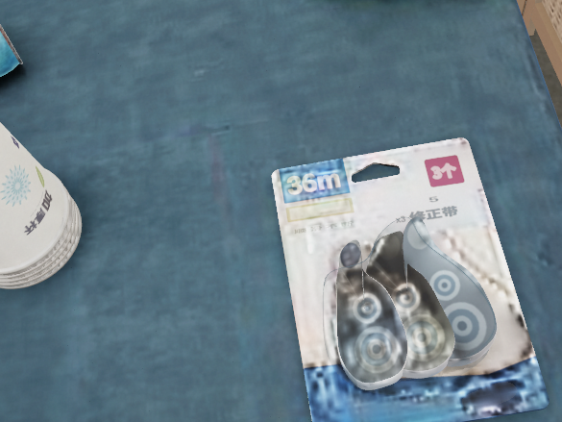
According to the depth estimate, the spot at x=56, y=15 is 58 cm from the camera.
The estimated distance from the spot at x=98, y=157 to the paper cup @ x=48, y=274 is 8 cm.
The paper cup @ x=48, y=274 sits 48 cm from the camera.
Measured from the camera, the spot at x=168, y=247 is 48 cm away.
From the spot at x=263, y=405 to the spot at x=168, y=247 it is 11 cm.
